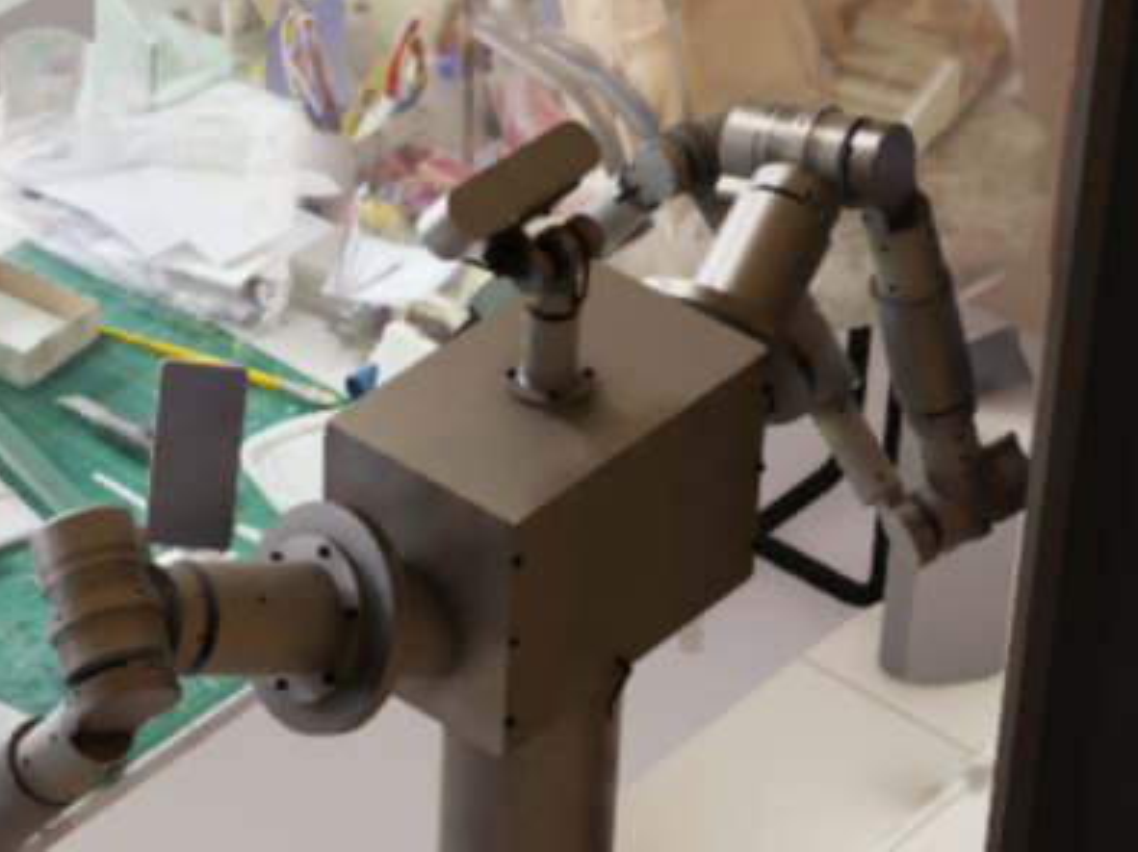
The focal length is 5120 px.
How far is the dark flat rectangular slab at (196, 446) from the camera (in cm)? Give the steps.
True span ≈ 16.1 cm
Endpoints: (186, 548), (205, 361)
Apparent span = √((205 - 186)² + (548 - 361)²) = 188 px
Distance from the camera = focal length · true span / apparent span = 5120 · 16.1 / 188 = 438.5 cm
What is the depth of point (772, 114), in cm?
402.3
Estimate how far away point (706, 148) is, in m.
4.215
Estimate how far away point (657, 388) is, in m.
3.729
